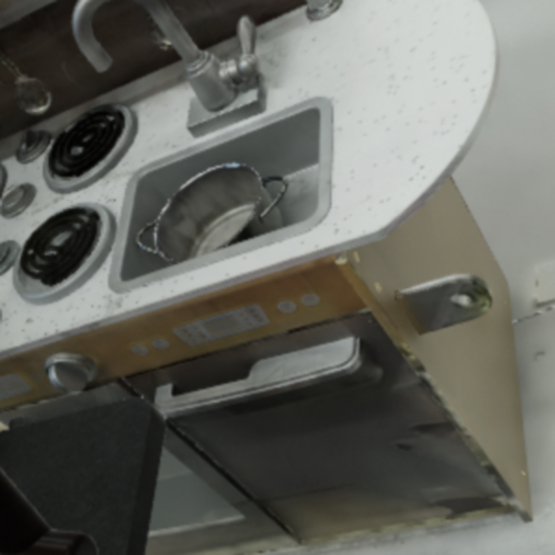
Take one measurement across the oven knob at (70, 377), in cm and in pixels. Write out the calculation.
Real size ≈ 4.7 cm
Edge pixels: (48, 377), (92, 377)
Size in pixels = 92 - 48 = 44 px
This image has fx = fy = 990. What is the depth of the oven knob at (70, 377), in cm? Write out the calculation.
Depth = focal length × real size / size in pixels = 990 × 4.7 / 44 = 105.8 cm
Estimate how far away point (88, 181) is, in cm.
114.3
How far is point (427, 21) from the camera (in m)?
0.999
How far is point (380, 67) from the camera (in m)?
0.995
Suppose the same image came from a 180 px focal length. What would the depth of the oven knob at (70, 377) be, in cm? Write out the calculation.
Depth = focal length × real size / size in pixels = 180 × 4.7 / 44 = 19.2 cm
